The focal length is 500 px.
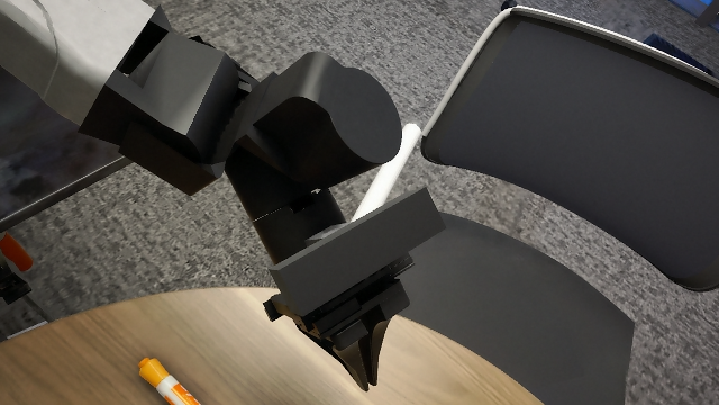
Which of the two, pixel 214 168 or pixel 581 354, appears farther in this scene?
pixel 581 354

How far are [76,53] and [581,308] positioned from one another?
0.872 m

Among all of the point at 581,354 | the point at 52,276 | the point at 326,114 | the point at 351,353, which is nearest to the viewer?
the point at 326,114

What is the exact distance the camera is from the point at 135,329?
1.661 feet

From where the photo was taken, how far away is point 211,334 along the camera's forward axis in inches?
20.29

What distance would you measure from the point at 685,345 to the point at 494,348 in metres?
0.917

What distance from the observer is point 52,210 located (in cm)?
131.9

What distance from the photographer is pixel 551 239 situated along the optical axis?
152.9 cm

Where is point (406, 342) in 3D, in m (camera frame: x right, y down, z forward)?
(0.051, 0.152, 0.544)

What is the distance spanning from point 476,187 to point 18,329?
1.285 m

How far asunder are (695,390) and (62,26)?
1632mm

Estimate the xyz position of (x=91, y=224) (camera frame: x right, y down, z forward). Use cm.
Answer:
(-70.6, 5.8, 131.7)

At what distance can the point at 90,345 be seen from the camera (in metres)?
0.491

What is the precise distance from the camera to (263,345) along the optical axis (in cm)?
51.8

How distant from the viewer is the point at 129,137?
10.83 inches

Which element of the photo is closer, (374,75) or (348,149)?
(348,149)

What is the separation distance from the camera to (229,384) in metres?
0.493
